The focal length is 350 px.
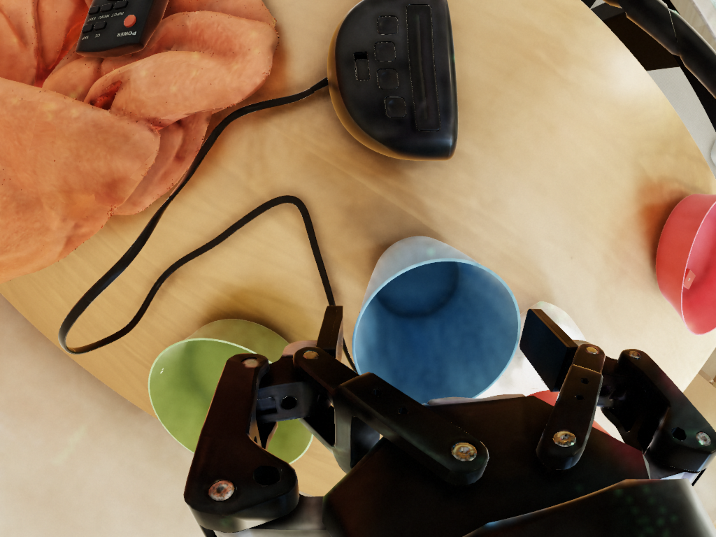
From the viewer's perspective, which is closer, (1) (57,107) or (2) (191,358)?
(1) (57,107)

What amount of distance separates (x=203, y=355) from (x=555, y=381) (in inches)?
9.20

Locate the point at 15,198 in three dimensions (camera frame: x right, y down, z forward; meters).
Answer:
(-0.184, -0.038, 0.123)

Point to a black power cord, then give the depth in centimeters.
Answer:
(145,232), 12.5 centimeters

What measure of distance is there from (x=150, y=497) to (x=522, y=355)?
12.60 inches

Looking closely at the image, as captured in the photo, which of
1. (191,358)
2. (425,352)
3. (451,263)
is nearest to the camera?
(425,352)

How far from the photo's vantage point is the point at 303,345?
0.403 ft

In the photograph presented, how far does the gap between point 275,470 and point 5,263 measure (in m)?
0.199

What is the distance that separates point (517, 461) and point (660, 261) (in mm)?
253

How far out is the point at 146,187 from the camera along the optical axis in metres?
0.174

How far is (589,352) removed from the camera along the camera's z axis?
10.6cm

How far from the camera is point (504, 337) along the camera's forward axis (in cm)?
15.9

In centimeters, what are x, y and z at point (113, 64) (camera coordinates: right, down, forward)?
(-13.2, -11.0, 13.5)

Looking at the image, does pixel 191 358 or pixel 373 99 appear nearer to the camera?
pixel 373 99

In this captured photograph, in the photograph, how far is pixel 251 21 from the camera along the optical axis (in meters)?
0.149

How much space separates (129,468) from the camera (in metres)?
0.234

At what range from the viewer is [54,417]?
219mm

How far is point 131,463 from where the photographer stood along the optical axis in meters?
0.240
